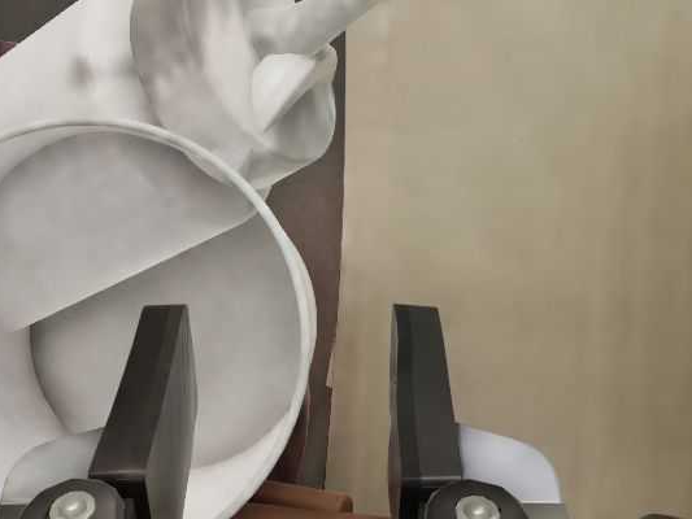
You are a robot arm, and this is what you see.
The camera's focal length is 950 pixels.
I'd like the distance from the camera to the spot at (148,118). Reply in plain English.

Along the camera's viewing axis, the spot at (148,118) is 15.8 cm out.

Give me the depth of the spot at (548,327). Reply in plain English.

The spot at (548,327) appears at a camera distance of 33.8 cm.

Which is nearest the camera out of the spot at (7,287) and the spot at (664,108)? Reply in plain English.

Between the spot at (7,287) and the spot at (664,108), the one closer to the camera is the spot at (7,287).

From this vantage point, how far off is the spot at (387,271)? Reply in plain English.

The spot at (387,271) is at a depth of 32.8 cm.

